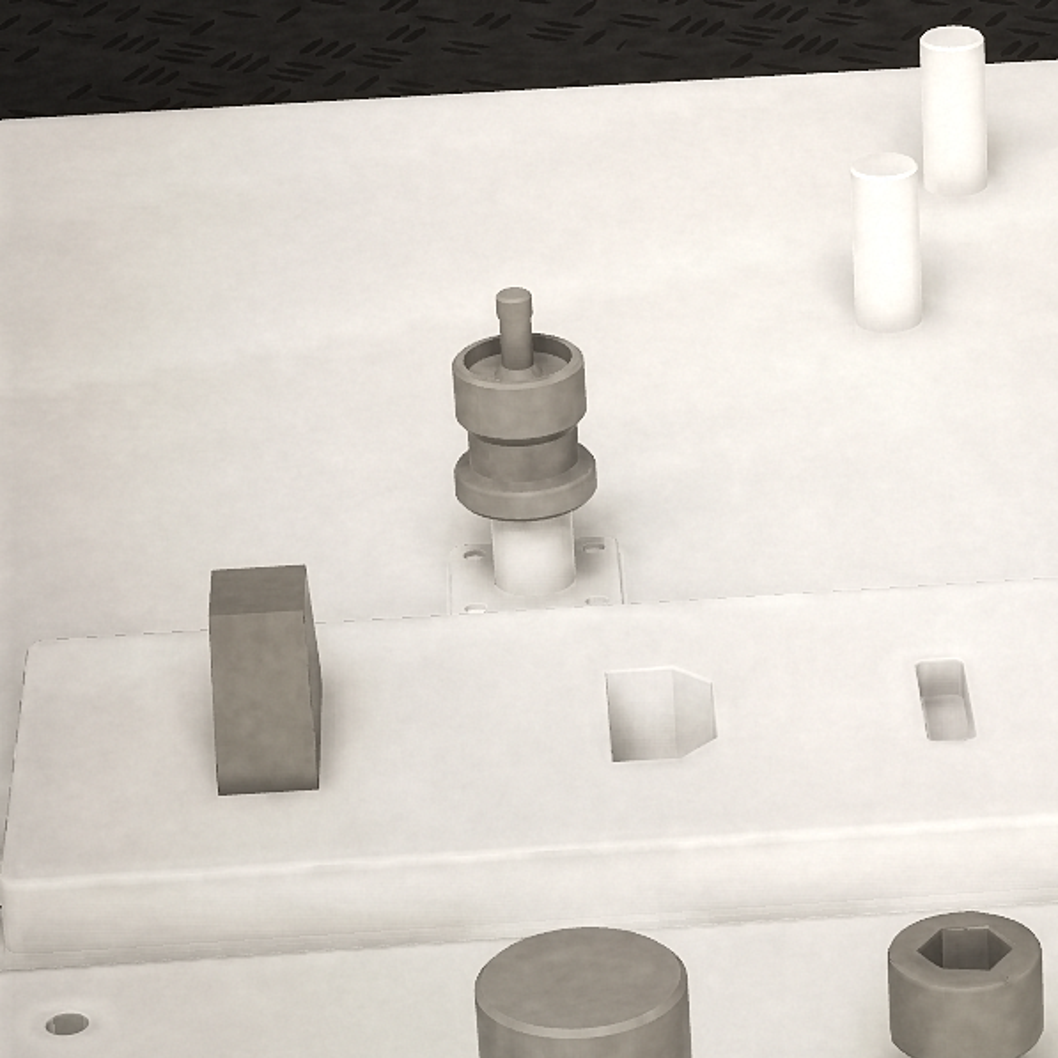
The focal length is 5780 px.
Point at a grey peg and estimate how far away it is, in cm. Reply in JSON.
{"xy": [560, 1053], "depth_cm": 42.5}
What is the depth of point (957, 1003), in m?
0.47
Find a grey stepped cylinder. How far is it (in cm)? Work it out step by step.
Position in the image: (546, 479)
Edge pixels: (522, 287), (526, 520)
Size in pixels = √((526 - 522)² + (520 - 287)²) = 233 px
Actual size ≈ 2.4 cm
Distance from the camera = focal length × actual size / size in pixels = 5780 × 2.4 / 233 = 59.5 cm
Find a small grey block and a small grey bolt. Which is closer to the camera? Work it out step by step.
Small grey block: pixel (254, 677), depth ≈ 54.1 cm
Small grey bolt: pixel (973, 1048), depth ≈ 47.4 cm
Compare the depths: 47.4 < 54.1
Closer to the camera: small grey bolt
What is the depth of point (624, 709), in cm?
56.5
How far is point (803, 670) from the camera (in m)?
0.56
